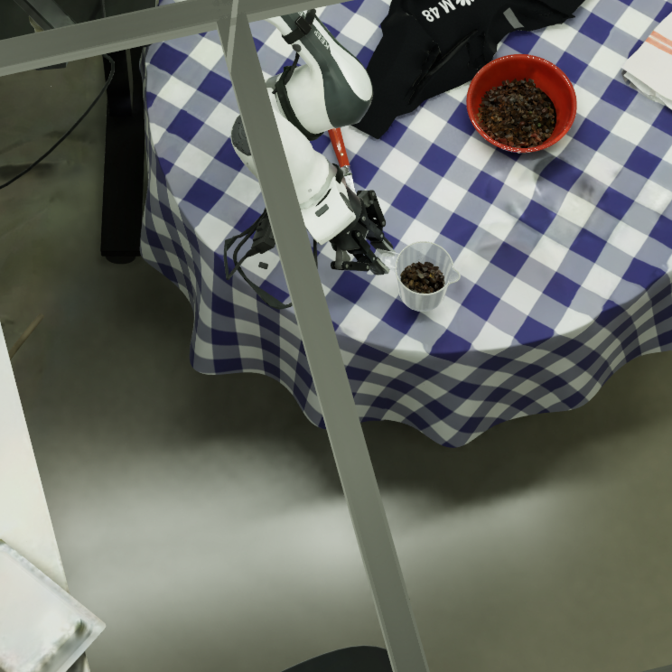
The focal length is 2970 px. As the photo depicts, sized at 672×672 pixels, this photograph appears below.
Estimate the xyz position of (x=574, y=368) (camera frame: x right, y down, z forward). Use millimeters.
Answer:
(360, 50, 4468)

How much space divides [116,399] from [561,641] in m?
0.864

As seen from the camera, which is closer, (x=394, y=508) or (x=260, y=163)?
(x=260, y=163)

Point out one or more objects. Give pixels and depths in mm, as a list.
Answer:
- coffee beans (518, 99): 4465 mm
- white rectangular container (0, 597): 4079 mm
- red bowl (494, 77): 4471 mm
- clear measuring cup (417, 253): 4268 mm

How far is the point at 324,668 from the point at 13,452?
0.578 meters

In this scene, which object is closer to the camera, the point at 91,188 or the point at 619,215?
the point at 619,215

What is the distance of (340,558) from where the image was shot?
195.74 inches

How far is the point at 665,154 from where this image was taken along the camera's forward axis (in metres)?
4.458

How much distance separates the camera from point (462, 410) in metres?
4.472

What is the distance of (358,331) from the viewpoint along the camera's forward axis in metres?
4.334

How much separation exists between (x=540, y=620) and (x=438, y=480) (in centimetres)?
29.8

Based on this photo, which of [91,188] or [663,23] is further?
[91,188]

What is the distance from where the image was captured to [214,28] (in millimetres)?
2320

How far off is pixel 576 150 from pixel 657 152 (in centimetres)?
12.1

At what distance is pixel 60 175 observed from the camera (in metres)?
5.255

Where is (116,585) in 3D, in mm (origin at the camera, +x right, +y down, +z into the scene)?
(-366, 416, 4948)

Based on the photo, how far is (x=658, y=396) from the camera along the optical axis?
5.098 m

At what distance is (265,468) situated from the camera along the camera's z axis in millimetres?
5036
